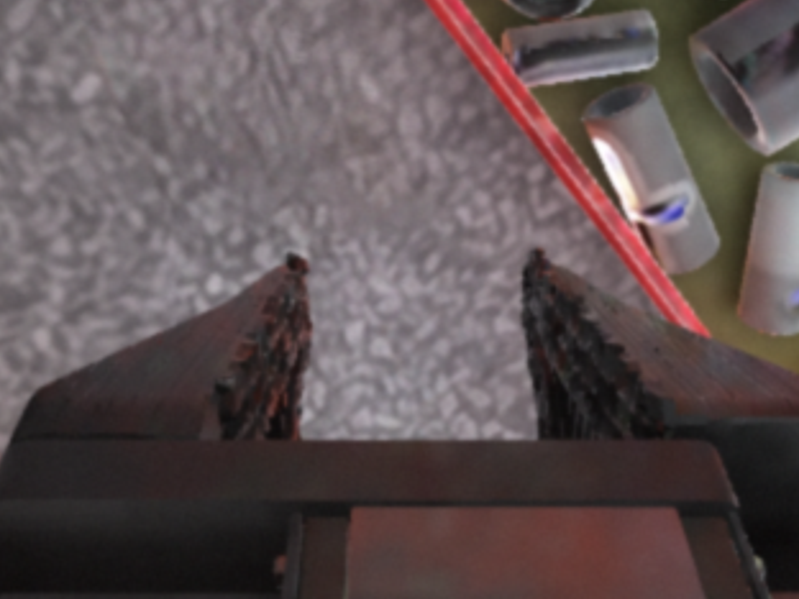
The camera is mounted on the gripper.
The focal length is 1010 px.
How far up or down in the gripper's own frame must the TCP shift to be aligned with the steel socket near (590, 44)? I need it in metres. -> 0.017 m up.
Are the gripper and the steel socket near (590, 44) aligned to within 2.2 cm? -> No.
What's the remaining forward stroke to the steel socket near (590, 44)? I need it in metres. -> 0.080 m.
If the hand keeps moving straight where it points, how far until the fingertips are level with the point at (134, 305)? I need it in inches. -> 3.0 in.
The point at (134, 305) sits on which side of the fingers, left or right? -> Left.
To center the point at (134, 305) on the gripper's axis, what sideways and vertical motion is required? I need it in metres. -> 0.074 m left and 0.055 m down.
